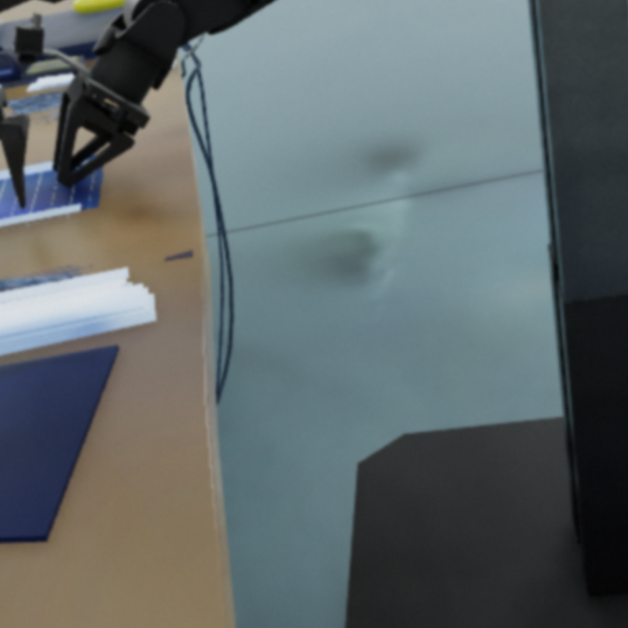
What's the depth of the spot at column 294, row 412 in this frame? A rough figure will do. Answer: 2.2 m
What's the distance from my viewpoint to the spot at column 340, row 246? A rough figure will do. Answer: 2.9 m
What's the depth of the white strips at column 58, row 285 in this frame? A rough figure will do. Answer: 0.9 m
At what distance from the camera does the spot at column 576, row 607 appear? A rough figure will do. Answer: 1.3 m
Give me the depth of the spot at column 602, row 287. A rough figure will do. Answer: 1.1 m
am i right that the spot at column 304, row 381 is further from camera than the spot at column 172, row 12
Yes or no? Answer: yes
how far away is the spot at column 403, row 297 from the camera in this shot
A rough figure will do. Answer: 2.6 m
